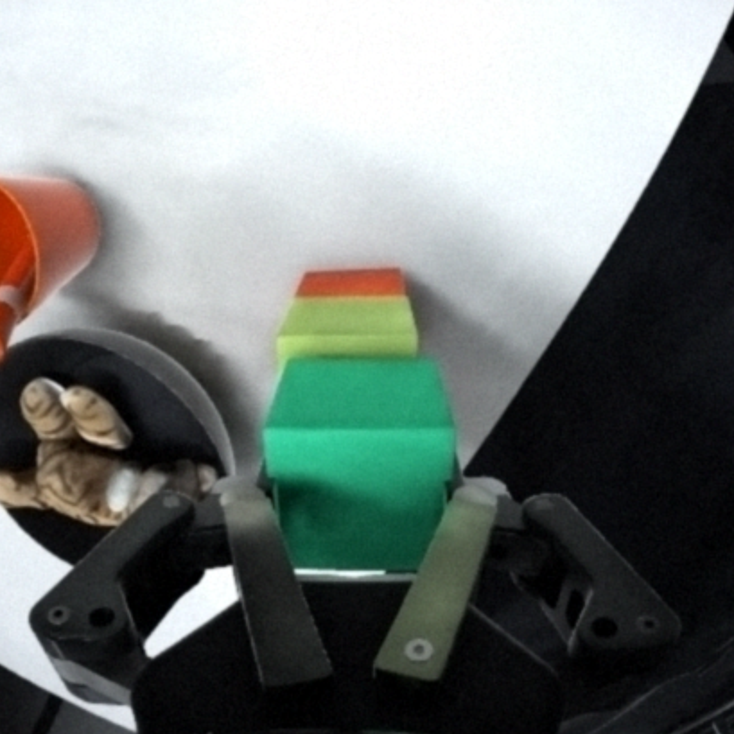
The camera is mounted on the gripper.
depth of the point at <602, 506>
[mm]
309 millimeters
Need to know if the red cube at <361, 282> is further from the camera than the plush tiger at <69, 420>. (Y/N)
N
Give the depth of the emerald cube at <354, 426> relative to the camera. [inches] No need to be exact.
6 inches
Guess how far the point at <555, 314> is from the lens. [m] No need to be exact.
0.31 meters
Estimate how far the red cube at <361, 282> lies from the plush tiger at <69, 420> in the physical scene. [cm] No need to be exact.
21 centimeters
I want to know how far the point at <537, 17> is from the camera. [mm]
241 millimeters
